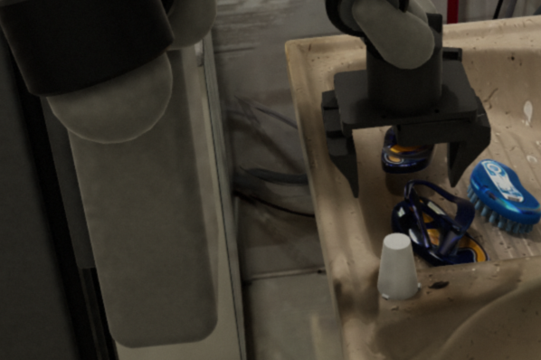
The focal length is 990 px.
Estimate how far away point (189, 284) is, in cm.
80.4
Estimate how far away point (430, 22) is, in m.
1.120
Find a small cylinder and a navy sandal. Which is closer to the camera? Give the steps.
Small cylinder: at (394, 285), depth ≈ 86.8 cm
Navy sandal: at (441, 234), depth ≈ 102.9 cm
Depths: 86.8 < 102.9
Closer: small cylinder
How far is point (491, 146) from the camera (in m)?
1.244
